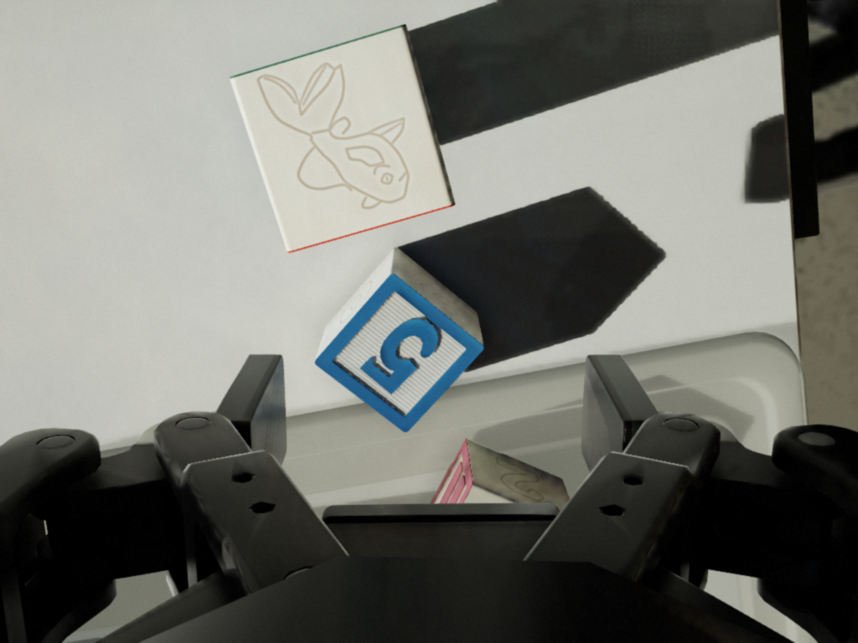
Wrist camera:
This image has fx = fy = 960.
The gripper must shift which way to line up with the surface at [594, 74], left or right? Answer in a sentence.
Relative to my fingers, the surface at [594, 74] is on my right.
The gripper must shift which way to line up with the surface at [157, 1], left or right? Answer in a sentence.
Relative to my fingers, the surface at [157, 1] is on my left.
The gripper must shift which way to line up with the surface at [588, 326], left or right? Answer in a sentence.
Relative to my fingers, the surface at [588, 326] is on my right.
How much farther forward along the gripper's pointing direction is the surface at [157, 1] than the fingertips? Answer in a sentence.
Depth-wise, along the approach, the surface at [157, 1] lies in front of the fingers by 6.4 centimeters.
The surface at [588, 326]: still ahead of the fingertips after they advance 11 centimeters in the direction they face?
no
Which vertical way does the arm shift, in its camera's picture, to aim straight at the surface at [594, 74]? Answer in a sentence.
In the camera picture, the jaws need to travel toward the surface at [594, 74] by going up.
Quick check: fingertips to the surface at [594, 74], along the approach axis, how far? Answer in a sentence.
The along-axis distance from the fingertips to the surface at [594, 74] works out to 6.6 centimeters.
